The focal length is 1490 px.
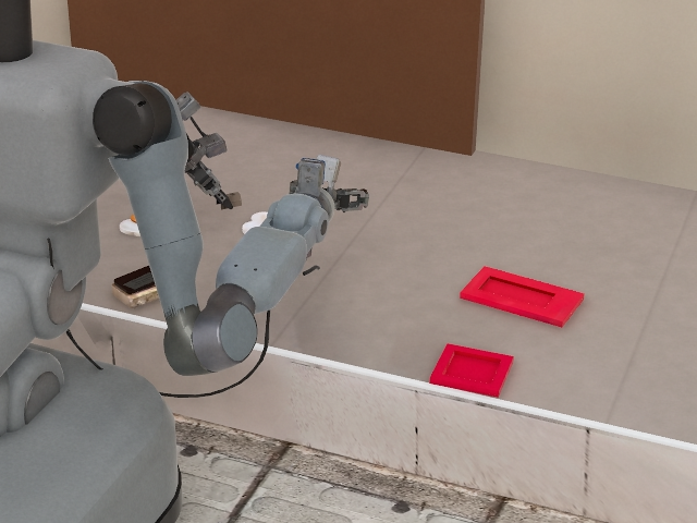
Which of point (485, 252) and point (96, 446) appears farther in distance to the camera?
point (485, 252)

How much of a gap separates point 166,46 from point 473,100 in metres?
0.742

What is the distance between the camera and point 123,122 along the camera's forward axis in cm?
215.1

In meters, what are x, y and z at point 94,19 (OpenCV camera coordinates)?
(-0.593, -0.566, 3.474)

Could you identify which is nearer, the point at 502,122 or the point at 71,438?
the point at 71,438

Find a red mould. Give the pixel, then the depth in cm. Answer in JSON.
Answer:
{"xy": [477, 376], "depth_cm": 254.1}

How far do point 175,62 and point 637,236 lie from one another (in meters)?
1.161

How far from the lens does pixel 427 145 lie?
3.303 metres

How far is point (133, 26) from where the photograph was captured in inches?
135.58

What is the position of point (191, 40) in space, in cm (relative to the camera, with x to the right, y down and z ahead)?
(-36.0, -50.4, 340.3)

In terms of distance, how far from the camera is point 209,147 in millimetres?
2845

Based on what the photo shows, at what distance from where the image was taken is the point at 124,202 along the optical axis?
10.072ft

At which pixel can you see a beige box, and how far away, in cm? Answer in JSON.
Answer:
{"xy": [144, 295], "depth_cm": 272.3}

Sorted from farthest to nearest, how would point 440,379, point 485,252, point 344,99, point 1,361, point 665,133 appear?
point 344,99
point 665,133
point 485,252
point 440,379
point 1,361

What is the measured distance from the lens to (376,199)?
10.147 ft

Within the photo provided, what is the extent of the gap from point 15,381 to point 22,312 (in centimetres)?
11.1

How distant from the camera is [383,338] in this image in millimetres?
2647

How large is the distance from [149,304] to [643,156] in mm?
1117

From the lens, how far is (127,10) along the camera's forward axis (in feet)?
11.246
